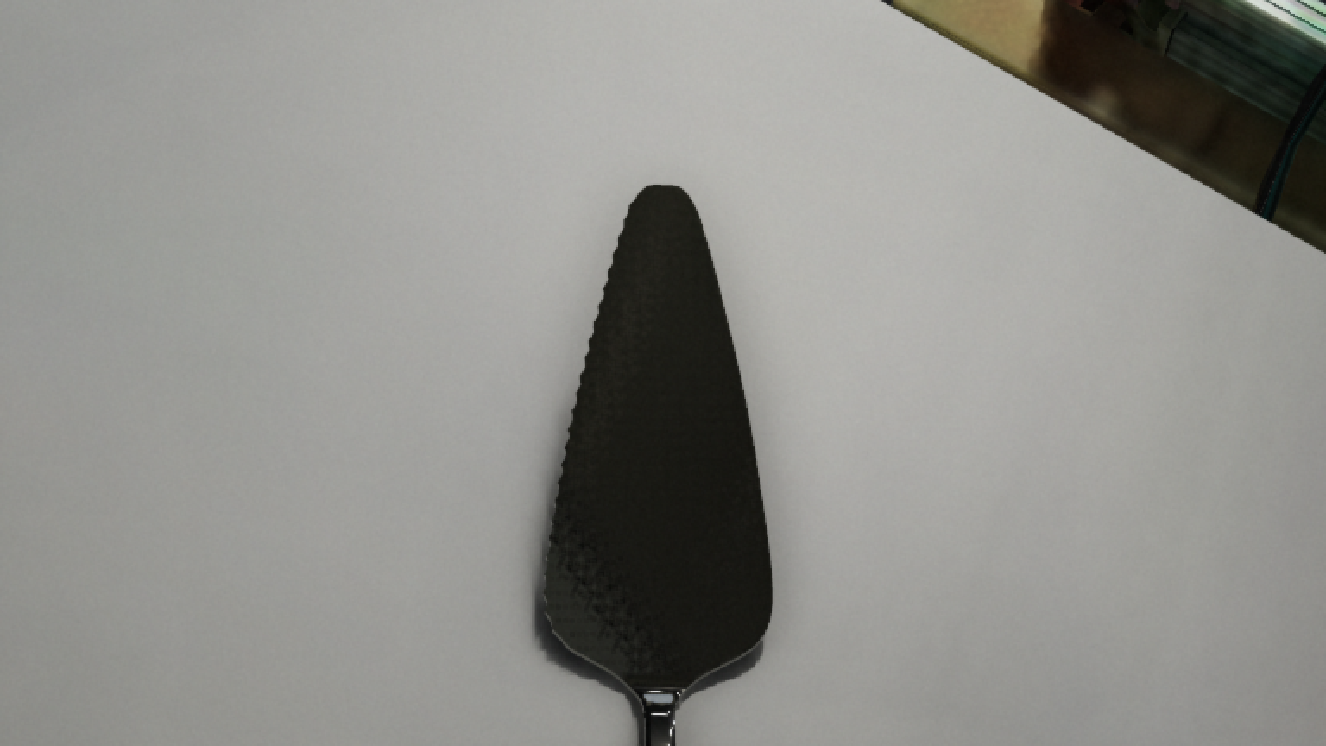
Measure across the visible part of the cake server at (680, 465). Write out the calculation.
Physical span ≈ 4.1 cm
Edges: (561, 465), (757, 465)
Span in the image = 757 - 561 = 196 px
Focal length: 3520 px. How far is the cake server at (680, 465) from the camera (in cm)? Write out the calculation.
Distance from the camera = focal length × physical span / span in the image = 3520 × 4.1 / 196 = 73.6 cm
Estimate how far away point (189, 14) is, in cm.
80.6
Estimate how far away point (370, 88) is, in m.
0.798
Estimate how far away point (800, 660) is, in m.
0.726
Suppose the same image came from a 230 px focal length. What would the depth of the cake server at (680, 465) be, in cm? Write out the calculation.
Distance from the camera = focal length × physical span / span in the image = 230 × 4.1 / 196 = 4.8 cm
